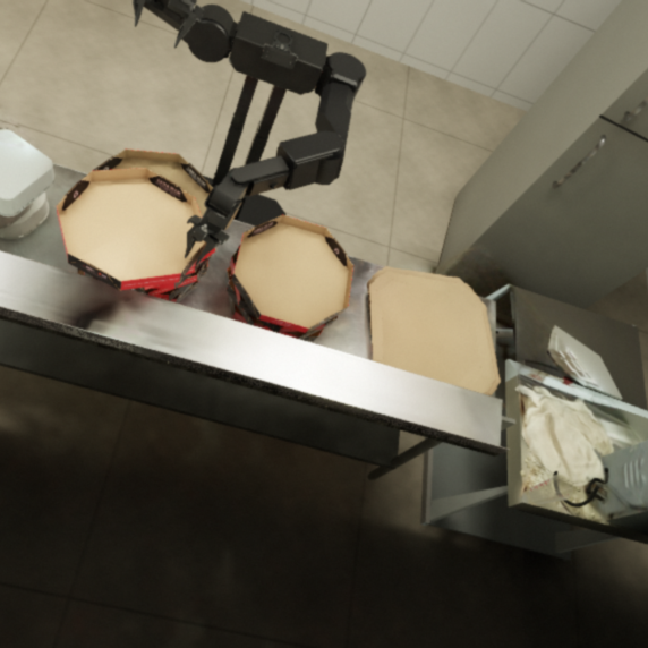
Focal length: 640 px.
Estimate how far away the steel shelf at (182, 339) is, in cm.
178.8
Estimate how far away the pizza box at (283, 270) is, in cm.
198.6
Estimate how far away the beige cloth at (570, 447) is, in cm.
227.2
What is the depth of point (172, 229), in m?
1.688
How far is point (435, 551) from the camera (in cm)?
278.5
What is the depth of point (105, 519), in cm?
245.5
